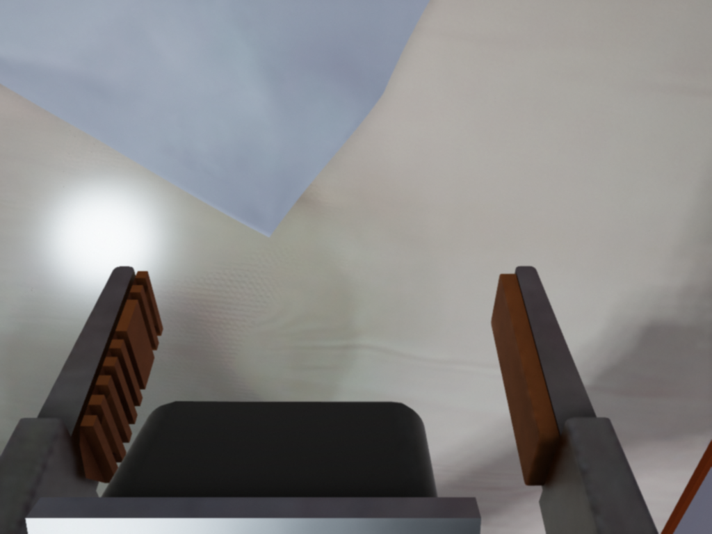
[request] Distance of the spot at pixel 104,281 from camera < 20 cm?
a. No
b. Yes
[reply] a
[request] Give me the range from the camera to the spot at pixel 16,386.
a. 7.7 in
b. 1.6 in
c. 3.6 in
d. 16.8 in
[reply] d
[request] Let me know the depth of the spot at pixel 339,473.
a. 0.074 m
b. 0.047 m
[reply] b
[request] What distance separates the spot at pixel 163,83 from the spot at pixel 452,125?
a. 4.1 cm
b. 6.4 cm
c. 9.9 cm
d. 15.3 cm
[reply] d
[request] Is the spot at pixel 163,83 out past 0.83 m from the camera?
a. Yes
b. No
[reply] b
